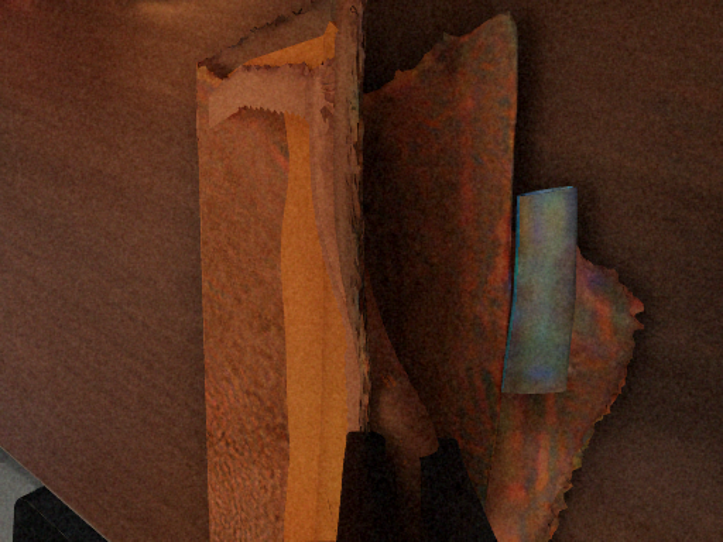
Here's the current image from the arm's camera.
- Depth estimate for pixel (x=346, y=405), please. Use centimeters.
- 11.5 centimeters.
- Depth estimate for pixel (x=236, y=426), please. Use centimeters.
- 14.7 centimeters.
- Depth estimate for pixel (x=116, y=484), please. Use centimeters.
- 19.9 centimeters.
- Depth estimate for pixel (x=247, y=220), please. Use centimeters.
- 13.3 centimeters.
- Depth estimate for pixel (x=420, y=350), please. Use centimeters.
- 11.7 centimeters.
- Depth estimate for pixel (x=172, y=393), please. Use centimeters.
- 17.4 centimeters.
